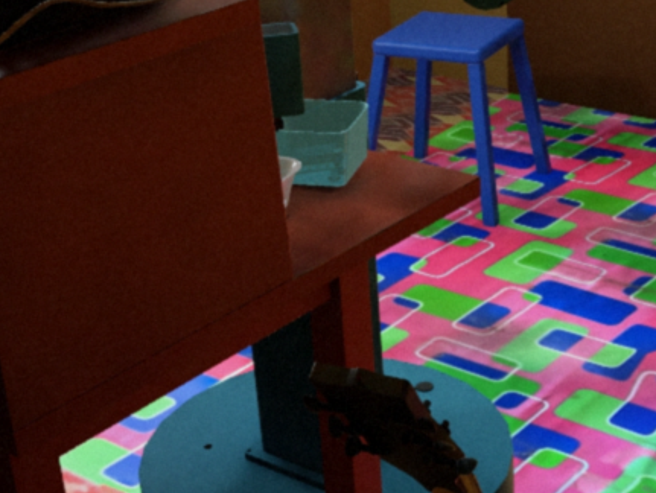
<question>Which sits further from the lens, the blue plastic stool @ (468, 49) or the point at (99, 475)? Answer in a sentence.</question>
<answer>Given the point at (99, 475) and the blue plastic stool @ (468, 49), the farther one from the lens is the blue plastic stool @ (468, 49).</answer>
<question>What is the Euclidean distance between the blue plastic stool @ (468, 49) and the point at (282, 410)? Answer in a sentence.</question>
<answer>The actual distance between the blue plastic stool @ (468, 49) and the point at (282, 410) is close to 1.55 m.</answer>
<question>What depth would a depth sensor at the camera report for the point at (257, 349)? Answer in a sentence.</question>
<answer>The range from the camera to the point at (257, 349) is 1.89 m.</answer>
